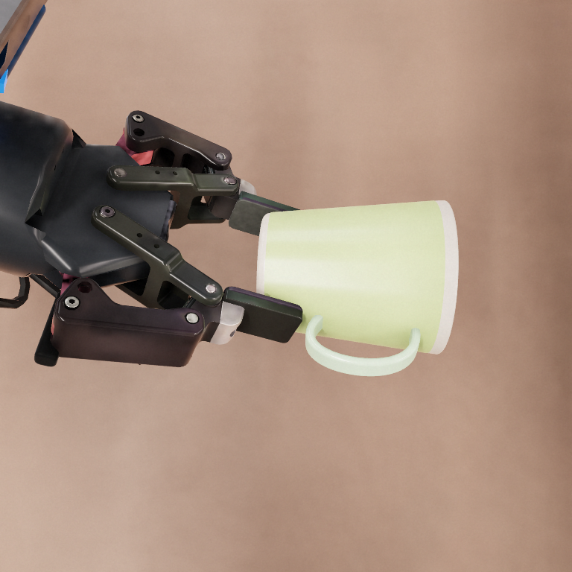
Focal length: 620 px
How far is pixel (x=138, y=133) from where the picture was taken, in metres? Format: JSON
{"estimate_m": 0.318}
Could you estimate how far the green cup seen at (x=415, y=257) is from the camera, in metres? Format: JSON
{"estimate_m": 0.273}
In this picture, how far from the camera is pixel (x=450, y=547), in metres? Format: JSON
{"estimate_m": 0.527}
